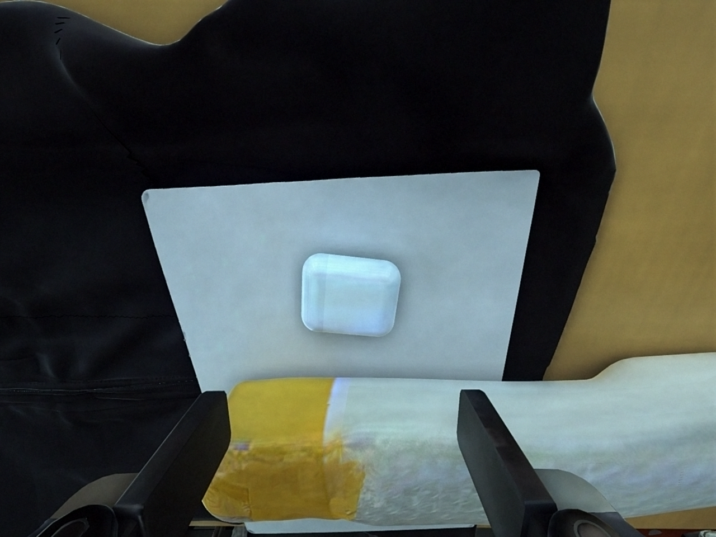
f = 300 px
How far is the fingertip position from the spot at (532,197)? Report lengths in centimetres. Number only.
13.2
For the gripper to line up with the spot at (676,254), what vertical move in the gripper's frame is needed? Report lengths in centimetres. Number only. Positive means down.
-3.2
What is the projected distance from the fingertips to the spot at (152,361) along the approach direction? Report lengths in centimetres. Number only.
8.8
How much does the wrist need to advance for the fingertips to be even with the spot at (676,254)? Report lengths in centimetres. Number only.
9.1
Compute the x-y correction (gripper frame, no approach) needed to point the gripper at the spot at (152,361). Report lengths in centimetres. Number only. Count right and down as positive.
(-13.4, 4.1)
